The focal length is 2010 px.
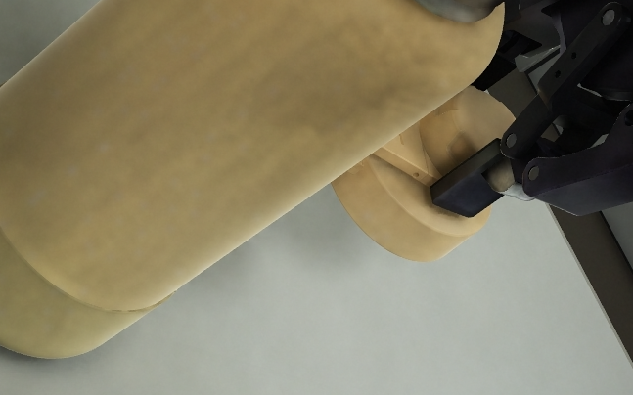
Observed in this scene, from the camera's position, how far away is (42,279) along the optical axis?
2.119 ft

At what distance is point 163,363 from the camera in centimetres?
72.9

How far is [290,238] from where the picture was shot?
815mm

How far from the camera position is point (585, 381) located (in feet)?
2.990

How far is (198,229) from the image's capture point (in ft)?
2.044

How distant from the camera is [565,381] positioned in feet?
2.953

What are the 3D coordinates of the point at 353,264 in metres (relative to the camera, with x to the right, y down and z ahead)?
(0.015, 0.028, 0.835)

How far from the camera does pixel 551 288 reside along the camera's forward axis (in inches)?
36.57

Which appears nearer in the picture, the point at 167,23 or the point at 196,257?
the point at 167,23

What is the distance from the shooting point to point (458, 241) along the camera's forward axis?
758 millimetres

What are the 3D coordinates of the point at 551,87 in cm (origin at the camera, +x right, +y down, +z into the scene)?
(8.1, -3.8, 70.0)

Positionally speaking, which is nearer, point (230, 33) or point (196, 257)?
point (230, 33)

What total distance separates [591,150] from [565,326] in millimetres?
253

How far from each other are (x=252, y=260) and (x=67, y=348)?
5.12 inches

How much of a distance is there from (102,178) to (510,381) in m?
0.308

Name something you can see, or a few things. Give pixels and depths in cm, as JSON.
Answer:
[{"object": "beige water bottle", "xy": [222, 71], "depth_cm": 58.0}]

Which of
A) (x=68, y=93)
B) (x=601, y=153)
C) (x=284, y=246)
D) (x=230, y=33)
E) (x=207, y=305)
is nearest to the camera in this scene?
(x=230, y=33)

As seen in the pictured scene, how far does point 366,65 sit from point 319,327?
0.830ft
